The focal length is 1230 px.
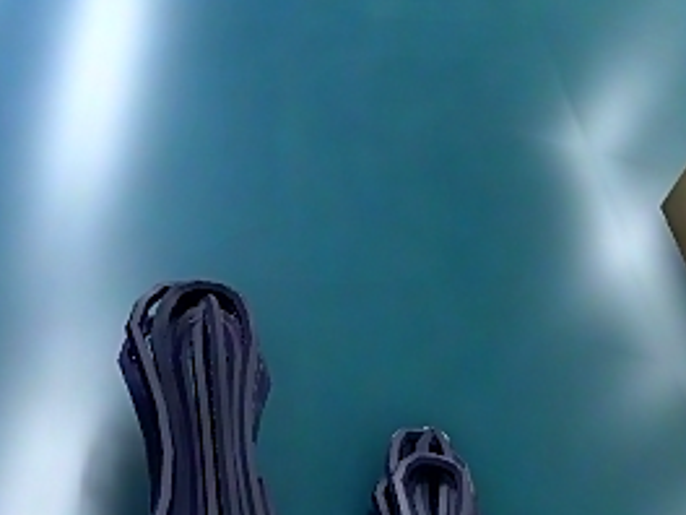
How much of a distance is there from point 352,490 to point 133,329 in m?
0.073

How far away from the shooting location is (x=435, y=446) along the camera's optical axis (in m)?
0.311

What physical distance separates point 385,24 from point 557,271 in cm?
14.8

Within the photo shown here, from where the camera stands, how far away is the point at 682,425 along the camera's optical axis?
14.55 inches

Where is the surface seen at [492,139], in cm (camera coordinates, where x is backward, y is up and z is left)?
(-46.6, 4.2, -5.3)

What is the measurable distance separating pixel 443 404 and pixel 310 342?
0.129 ft

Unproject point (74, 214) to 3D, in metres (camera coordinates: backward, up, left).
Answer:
(-0.343, 0.012, 0.076)

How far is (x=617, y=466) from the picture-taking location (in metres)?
0.344

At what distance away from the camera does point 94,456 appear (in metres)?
0.277

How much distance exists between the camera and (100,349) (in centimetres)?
30.5

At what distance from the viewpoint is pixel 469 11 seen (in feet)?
1.797

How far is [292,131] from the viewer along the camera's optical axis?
42.0cm

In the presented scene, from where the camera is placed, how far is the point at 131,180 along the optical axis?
366 mm

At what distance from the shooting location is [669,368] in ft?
1.280

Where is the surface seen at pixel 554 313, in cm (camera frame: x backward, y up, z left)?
(-39.1, -1.8, -6.4)
